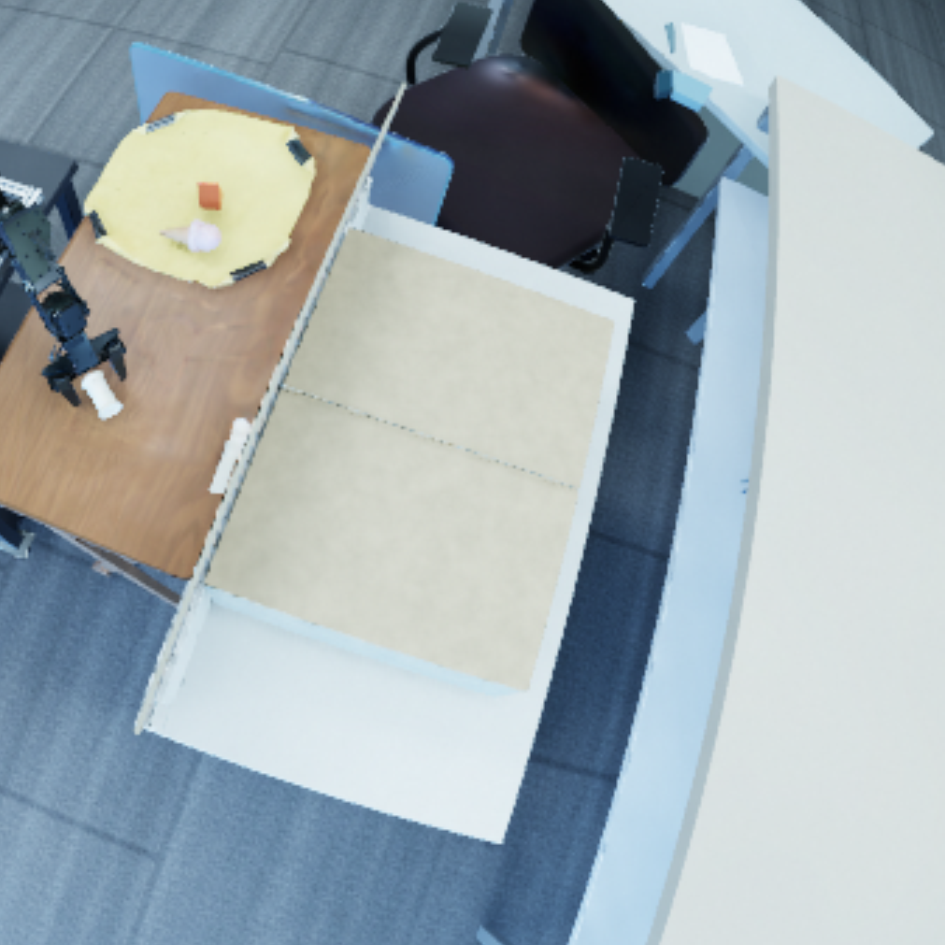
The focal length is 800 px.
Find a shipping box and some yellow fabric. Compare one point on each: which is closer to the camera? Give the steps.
Shipping box: at (377, 514), depth ≈ 89.9 cm
Yellow fabric: at (253, 155), depth ≈ 109.7 cm
Comparison: 89.9 < 109.7
Closer: shipping box
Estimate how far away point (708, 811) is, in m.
0.790
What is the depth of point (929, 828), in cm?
79.4
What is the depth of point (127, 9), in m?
2.138
